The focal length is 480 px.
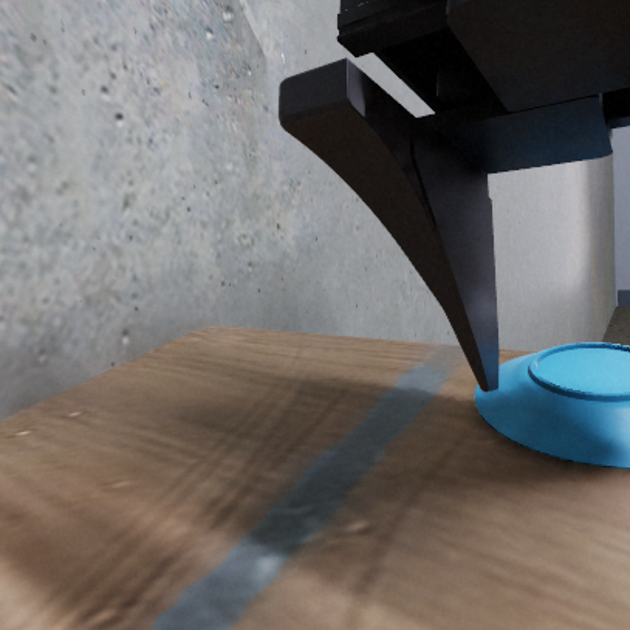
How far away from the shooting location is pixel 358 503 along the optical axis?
16.3 centimetres

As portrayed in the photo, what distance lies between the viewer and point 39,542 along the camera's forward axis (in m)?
0.17

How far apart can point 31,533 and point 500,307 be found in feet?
3.23

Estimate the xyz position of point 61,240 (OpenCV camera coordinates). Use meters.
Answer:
(-0.164, -0.049, 0.311)

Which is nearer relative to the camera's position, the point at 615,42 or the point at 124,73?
the point at 615,42

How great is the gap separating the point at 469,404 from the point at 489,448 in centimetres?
3.3

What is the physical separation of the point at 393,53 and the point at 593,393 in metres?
0.14

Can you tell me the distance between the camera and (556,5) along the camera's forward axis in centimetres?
8.2

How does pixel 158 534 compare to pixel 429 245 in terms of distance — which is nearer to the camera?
pixel 429 245

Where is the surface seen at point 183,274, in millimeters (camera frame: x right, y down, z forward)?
(-105, -33, 387)

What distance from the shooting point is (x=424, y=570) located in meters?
0.13

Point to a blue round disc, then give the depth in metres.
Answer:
(585, 398), 0.174 metres

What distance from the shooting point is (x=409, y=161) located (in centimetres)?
12.0

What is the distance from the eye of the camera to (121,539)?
0.551 feet

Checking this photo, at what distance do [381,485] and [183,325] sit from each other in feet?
0.85

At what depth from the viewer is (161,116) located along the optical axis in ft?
1.19

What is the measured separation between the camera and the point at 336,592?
0.432 feet
